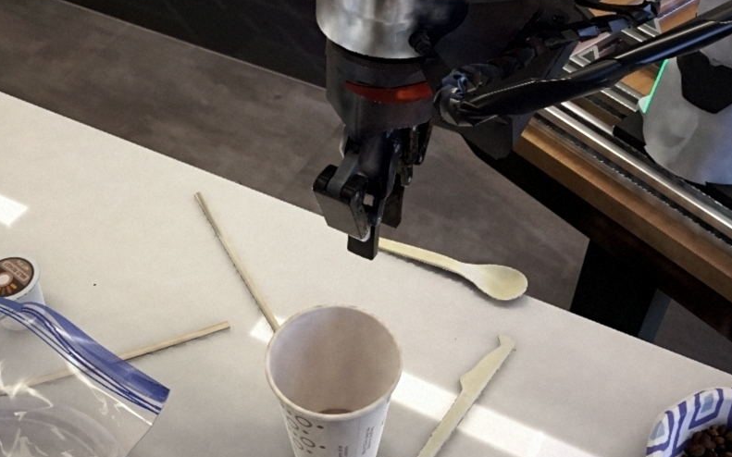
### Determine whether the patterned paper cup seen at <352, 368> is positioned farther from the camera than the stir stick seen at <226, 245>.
No

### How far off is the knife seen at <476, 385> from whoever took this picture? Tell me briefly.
Roughly 669 millimetres.

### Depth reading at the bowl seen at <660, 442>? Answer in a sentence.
Its depth is about 600 millimetres.

